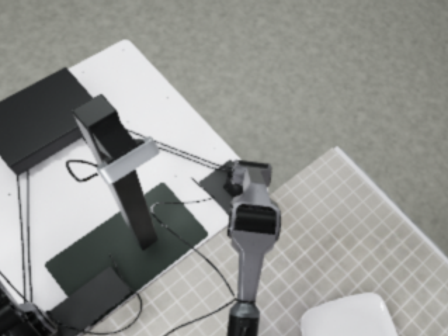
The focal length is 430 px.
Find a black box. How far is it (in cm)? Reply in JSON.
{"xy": [49, 101], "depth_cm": 116.2}
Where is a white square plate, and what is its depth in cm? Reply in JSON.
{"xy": [354, 325], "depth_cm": 108.2}
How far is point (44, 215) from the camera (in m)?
1.096
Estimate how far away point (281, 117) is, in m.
2.204
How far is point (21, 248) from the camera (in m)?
1.054
